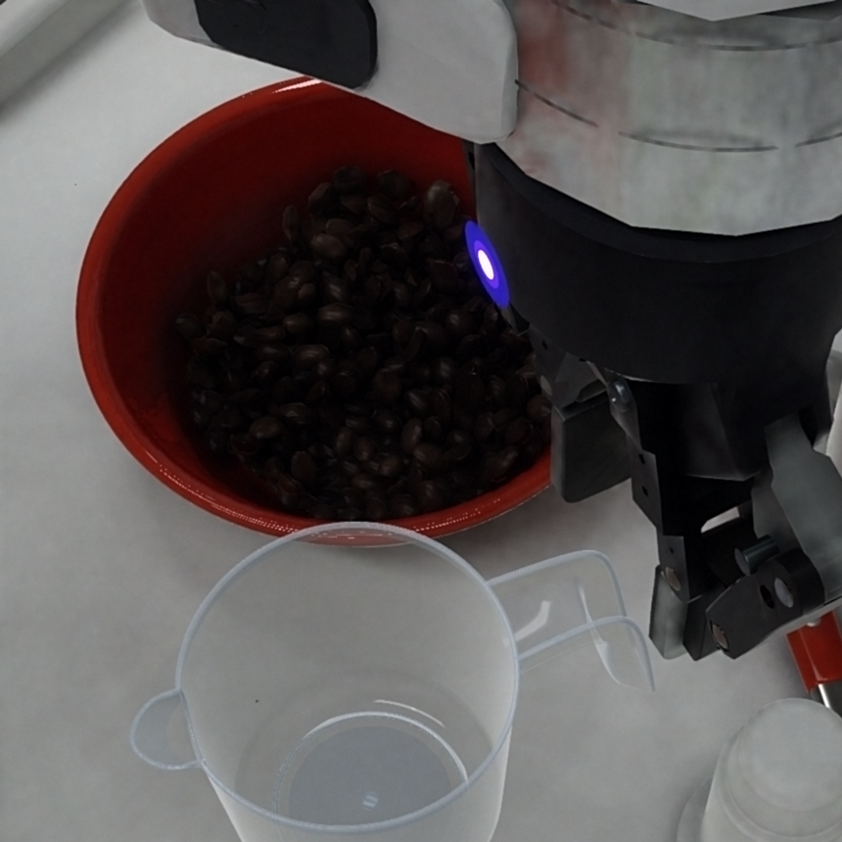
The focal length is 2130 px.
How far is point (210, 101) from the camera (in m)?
0.709
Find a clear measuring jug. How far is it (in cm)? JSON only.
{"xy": [397, 766], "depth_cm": 59.1}
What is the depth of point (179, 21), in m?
0.333
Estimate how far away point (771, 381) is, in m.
0.372
